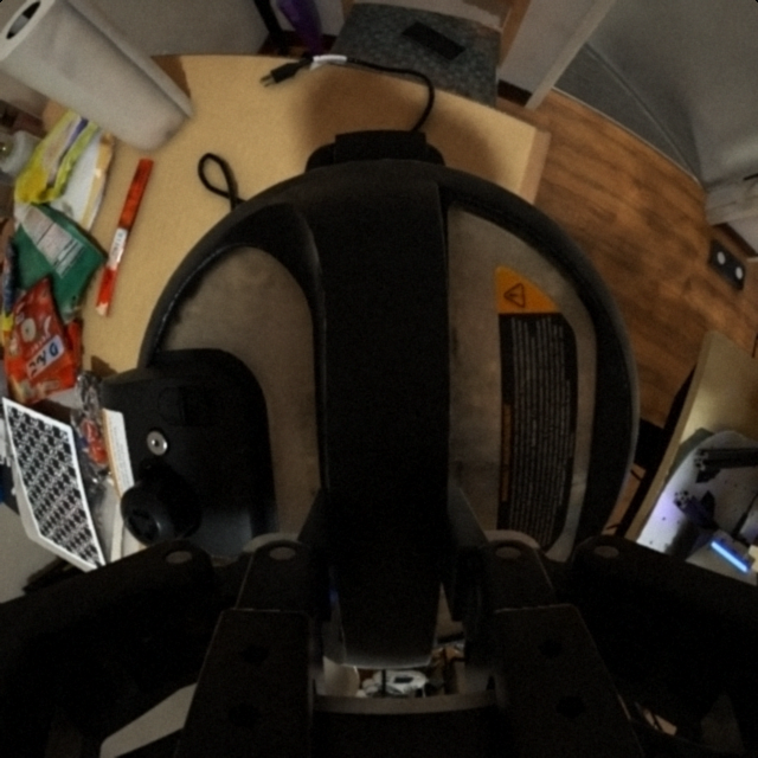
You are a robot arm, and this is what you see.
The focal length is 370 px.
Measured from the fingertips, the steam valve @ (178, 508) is 8.0 cm away.
